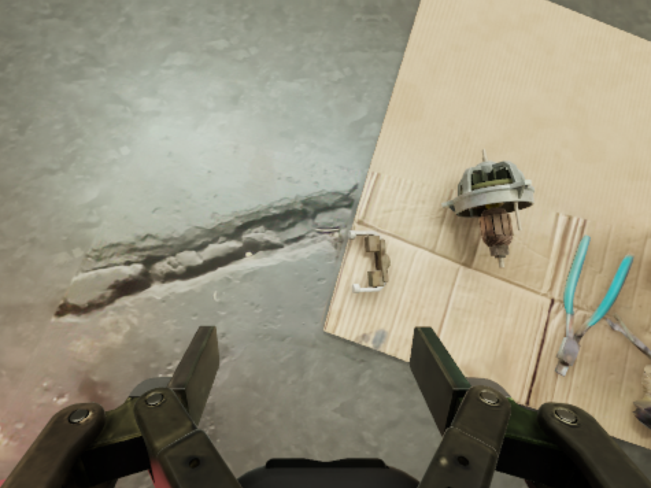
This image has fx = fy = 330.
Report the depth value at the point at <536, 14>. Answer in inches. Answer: 26.2 in
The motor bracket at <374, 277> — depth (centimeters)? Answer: 51.4 cm
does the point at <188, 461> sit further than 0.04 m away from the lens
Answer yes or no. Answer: Yes
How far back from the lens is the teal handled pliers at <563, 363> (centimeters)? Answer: 55.4 cm
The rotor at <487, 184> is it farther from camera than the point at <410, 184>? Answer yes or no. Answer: No
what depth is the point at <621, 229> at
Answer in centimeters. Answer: 62.0 cm
